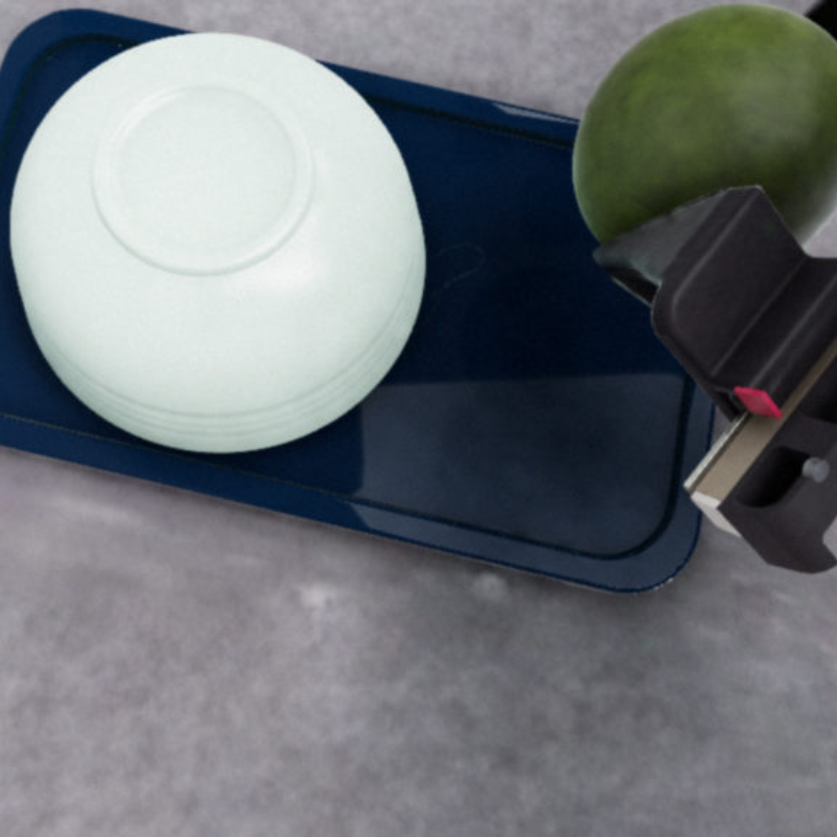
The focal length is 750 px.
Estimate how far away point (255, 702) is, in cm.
23.9
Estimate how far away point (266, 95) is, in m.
0.208
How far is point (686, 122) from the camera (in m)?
0.163
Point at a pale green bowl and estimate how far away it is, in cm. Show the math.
Pixel: (179, 202)
Opposite edges: (165, 37), (268, 447)
Size in the image = sqrt((268 - 165)**2 + (447 - 37)**2) = 423 px
Physical size ~ 12.4 cm
Depth = focal length * physical size / size in the image = 750 * 12.4 / 423 = 22.0 cm
